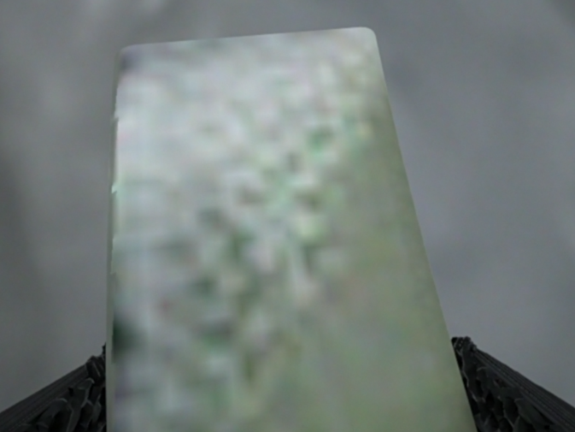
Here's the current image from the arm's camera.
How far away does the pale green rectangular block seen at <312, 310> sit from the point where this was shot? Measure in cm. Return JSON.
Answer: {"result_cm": 7.4}
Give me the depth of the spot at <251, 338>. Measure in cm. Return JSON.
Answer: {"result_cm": 7.1}
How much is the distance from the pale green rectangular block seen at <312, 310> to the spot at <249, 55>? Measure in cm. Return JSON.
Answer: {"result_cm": 5.8}
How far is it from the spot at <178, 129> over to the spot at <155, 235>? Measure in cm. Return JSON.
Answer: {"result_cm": 2.3}
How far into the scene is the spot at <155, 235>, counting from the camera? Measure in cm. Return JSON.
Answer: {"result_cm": 7.6}
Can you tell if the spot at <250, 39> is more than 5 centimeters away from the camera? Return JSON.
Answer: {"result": true}
